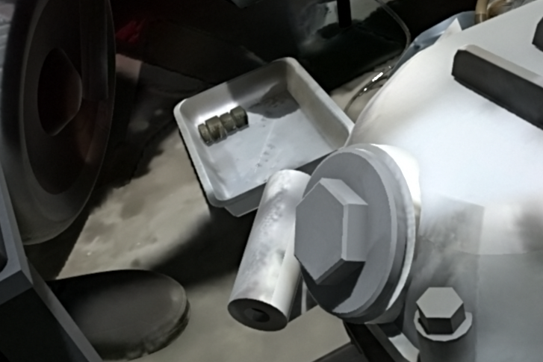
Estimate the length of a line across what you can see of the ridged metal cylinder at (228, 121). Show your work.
Real size ≈ 8.1 cm
Edge pixels: (201, 135), (246, 113)
Size in pixels = √((246 - 201)² + (135 - 113)²) = 50 px
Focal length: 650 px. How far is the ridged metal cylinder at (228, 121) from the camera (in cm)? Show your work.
Distance = focal length × real size / size in pixels = 650 × 8.1 / 50 = 105.3 cm
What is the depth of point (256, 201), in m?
0.868
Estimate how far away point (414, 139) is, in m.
0.151
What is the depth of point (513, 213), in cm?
12.5
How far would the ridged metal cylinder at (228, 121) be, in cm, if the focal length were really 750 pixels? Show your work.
Distance = focal length × real size / size in pixels = 750 × 8.1 / 50 = 121.5 cm
